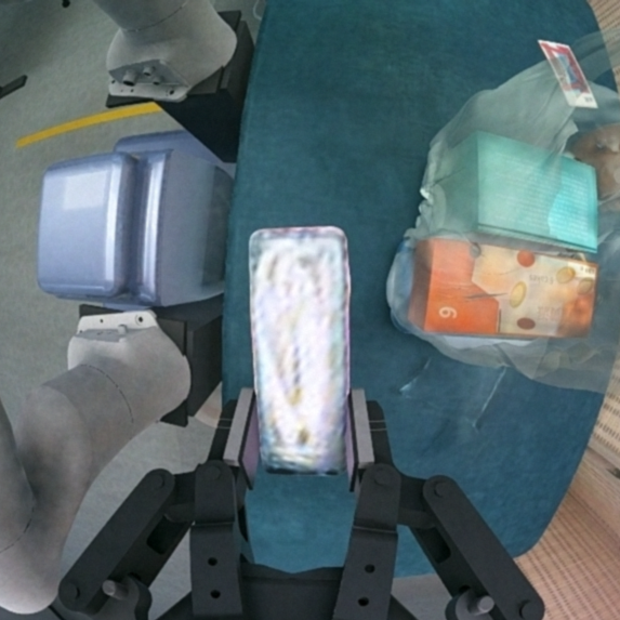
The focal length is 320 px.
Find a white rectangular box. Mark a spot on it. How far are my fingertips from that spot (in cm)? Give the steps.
Where the fingertips would meet: at (302, 413), depth ≈ 12.4 cm
White rectangular box: at (310, 395), depth ≈ 11.6 cm
Forward = object depth − fingertip depth = 11.6 − 12.4 = -0.8 cm
Right of the fingertips ≈ 0.3 cm
Down from the fingertips ≈ -1.0 cm
Distance = √(forward² + right² + down²) = √((-0.8)² + 0.3² + (-1.0)²) = 1.3 cm
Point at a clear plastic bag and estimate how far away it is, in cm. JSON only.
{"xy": [609, 335], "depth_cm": 11.6}
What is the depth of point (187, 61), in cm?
29.9
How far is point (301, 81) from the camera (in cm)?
36.1
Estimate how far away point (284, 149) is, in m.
0.380
